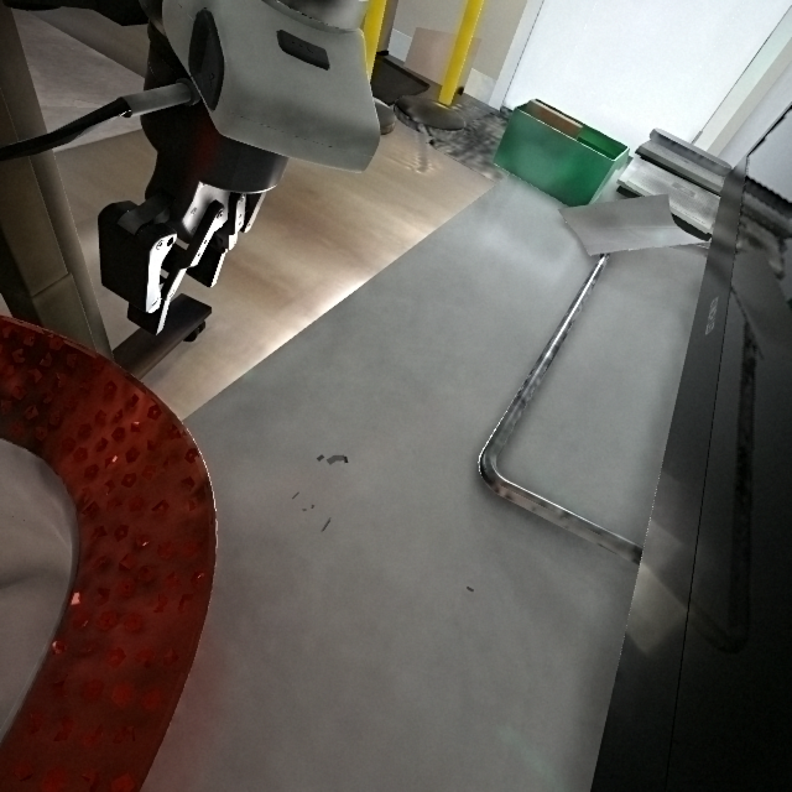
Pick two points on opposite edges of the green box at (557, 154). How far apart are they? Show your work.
Actual size ≈ 14.6 cm
Edges: (506, 127), (608, 181)
Apparent size = √((608 − 506)² + (181 − 127)²) = 115 px
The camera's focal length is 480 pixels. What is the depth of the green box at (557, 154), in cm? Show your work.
Depth = focal length × actual size / apparent size = 480 × 14.6 / 115 = 60.9 cm
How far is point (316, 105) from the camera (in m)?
0.177
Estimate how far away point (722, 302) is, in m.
0.395
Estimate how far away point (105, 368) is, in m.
0.161
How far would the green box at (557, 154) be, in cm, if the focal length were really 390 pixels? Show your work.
Depth = focal length × actual size / apparent size = 390 × 14.6 / 115 = 49.5 cm
